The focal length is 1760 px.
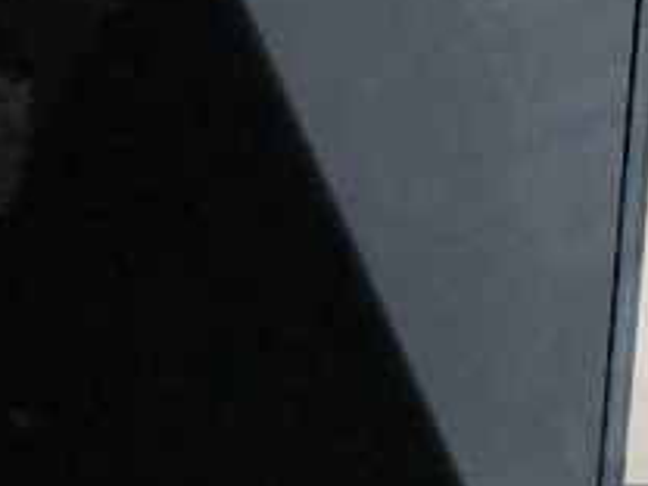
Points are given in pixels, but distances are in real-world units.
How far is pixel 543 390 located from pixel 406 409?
0.50 inches

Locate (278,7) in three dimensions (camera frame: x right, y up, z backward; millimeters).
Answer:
(-4, 20, -148)

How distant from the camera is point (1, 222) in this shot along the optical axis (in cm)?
15.5

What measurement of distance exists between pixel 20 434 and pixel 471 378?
0.04 m

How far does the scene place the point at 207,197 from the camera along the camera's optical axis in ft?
0.51

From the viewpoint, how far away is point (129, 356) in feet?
0.53

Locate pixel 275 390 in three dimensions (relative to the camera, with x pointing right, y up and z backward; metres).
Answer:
(-0.004, -0.014, -0.162)

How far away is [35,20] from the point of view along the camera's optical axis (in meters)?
0.15

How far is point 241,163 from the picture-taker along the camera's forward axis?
153 millimetres

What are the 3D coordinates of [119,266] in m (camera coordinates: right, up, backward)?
(-0.018, -0.002, -0.157)

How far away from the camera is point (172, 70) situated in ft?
0.49

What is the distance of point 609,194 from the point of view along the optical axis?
0.508 feet

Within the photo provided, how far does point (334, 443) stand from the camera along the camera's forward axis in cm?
16.4

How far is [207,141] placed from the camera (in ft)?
0.50
